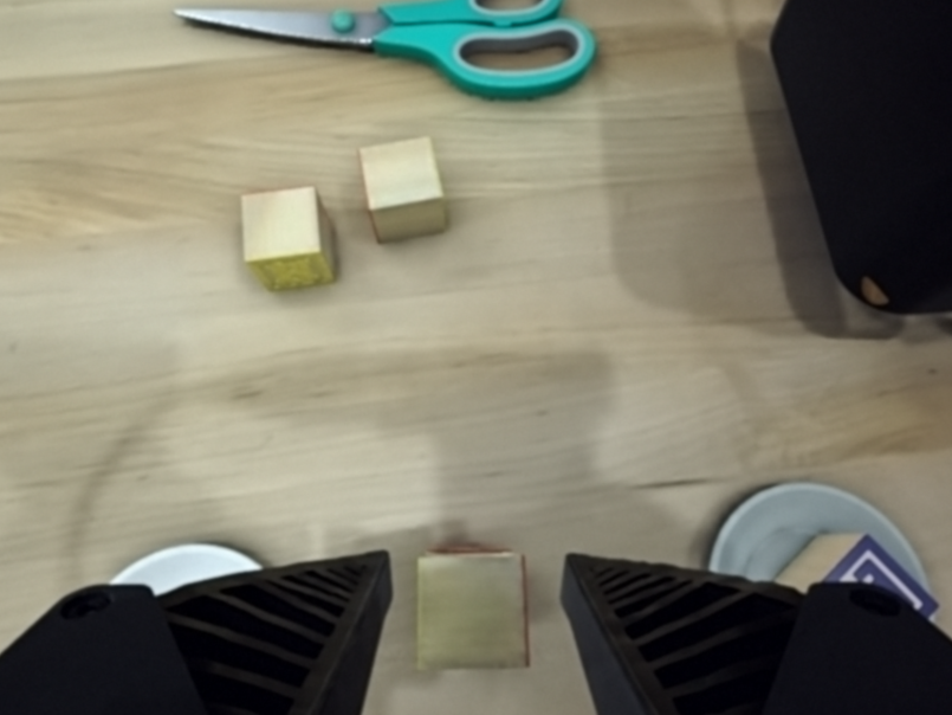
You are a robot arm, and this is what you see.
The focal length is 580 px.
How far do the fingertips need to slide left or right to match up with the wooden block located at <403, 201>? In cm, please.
2.9 centimeters to the left.

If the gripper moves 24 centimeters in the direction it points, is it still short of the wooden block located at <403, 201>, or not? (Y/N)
N.

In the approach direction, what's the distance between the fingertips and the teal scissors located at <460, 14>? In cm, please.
Around 18.9 centimeters forward.

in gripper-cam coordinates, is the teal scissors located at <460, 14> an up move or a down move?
Up.

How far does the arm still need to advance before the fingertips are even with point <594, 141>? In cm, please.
Around 16.7 centimeters forward.

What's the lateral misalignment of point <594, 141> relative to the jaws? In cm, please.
Close to 5.6 centimeters to the right.

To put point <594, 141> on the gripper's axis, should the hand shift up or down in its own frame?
The gripper should go up.

